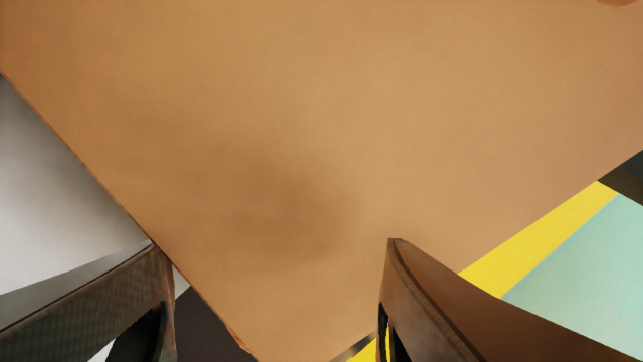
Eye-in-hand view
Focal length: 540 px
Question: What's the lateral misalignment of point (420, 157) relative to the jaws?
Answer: 28 mm right

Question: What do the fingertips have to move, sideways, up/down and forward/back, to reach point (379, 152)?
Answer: 19 mm right, 19 mm up, 10 mm forward

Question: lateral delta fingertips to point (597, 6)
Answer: 61 mm right

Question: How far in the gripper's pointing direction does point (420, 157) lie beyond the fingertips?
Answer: 13 mm

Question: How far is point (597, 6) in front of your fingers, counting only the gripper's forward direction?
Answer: 25 mm

